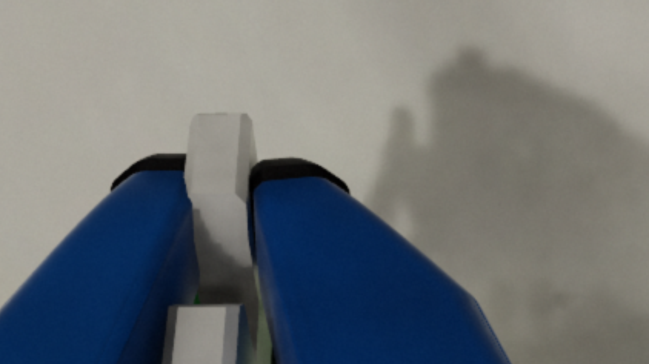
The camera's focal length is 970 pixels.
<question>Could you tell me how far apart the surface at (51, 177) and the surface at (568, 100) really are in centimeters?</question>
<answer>Just about 14.0 centimetres.</answer>
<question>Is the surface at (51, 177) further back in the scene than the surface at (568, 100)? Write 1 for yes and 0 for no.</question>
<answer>1</answer>
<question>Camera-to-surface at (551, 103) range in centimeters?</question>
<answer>Close to 21.8 centimetres.</answer>
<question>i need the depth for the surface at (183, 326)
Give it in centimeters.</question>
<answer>Estimated at 8.0 centimetres.</answer>
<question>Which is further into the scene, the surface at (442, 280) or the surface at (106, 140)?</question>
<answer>I think the surface at (106, 140).</answer>
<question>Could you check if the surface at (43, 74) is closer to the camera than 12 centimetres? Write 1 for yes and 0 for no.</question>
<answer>0</answer>
